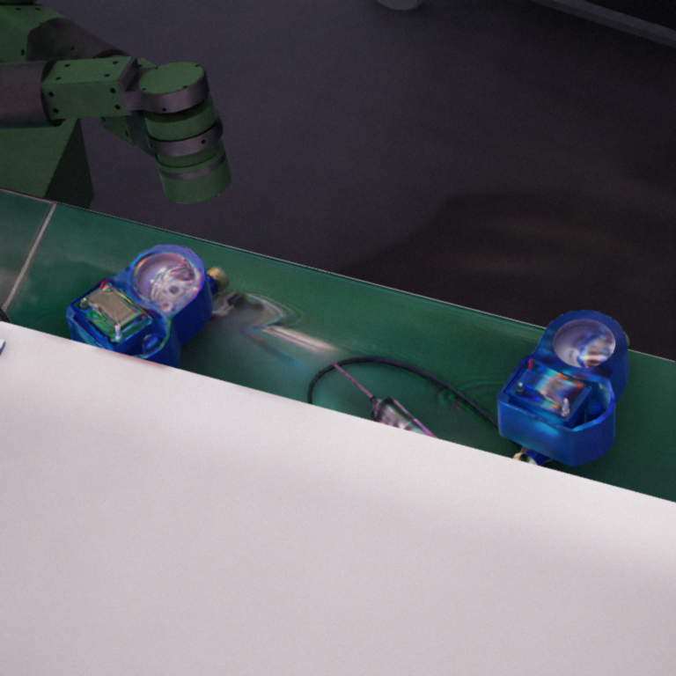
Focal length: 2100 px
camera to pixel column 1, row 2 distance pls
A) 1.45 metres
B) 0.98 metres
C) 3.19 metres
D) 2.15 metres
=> D
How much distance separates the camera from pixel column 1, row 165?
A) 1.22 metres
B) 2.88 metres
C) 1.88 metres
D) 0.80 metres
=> B
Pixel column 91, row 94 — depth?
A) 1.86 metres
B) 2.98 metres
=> A
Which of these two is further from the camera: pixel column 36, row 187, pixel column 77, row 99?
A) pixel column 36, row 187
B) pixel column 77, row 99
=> A
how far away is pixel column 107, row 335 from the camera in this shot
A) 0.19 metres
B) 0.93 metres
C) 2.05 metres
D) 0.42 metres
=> C
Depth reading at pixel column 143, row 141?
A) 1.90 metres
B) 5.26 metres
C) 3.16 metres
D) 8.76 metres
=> A
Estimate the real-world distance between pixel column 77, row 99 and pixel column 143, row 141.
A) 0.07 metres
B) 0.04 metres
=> A
